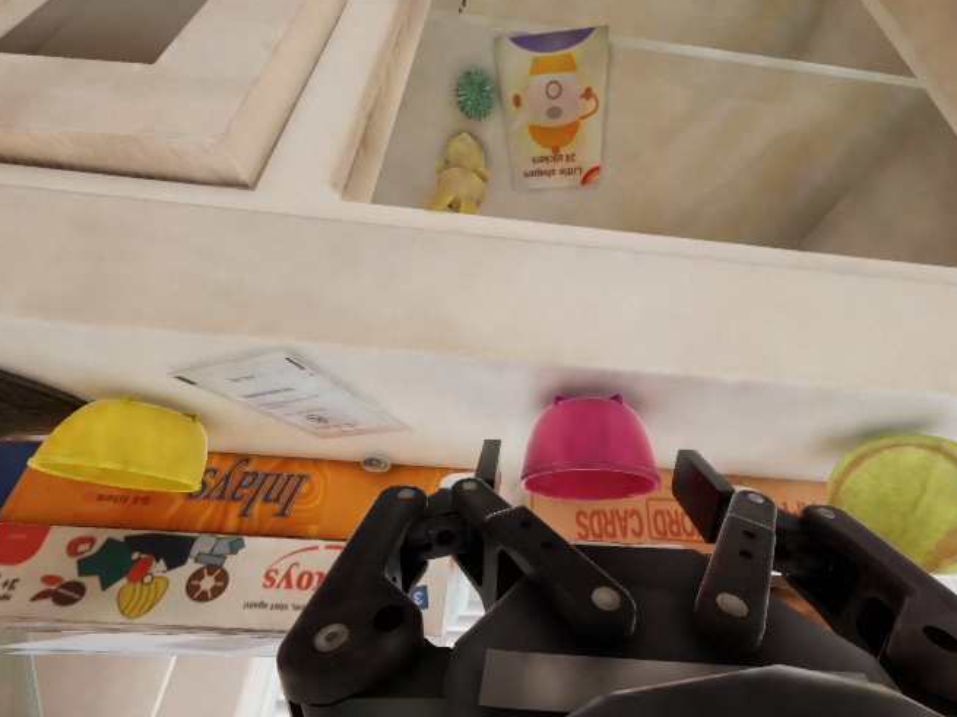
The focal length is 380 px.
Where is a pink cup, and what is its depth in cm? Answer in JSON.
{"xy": [574, 465], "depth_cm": 13.5}
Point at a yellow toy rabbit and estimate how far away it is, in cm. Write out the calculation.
Position in the image: (452, 186)
Opposite edges: (433, 168), (486, 181)
Apparent span = sqrt((486 - 433)^2 + (181 - 168)^2) = 55 px
True span: about 5.8 cm
Distance from the camera = focal length * true span / apparent span = 380 * 5.8 / 55 = 40.1 cm
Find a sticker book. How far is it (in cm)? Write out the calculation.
Position in the image: (535, 83)
Opposite edges: (505, 115), (604, 103)
Apparent span = sqrt((604 - 505)^2 + (115 - 103)^2) = 100 px
True span: about 10.4 cm
Distance from the camera = focal length * true span / apparent span = 380 * 10.4 / 100 = 39.5 cm
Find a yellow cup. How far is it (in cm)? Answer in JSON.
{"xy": [108, 457], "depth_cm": 16.0}
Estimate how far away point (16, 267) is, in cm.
13.3
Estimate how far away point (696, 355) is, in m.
0.14
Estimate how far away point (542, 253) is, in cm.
15.9
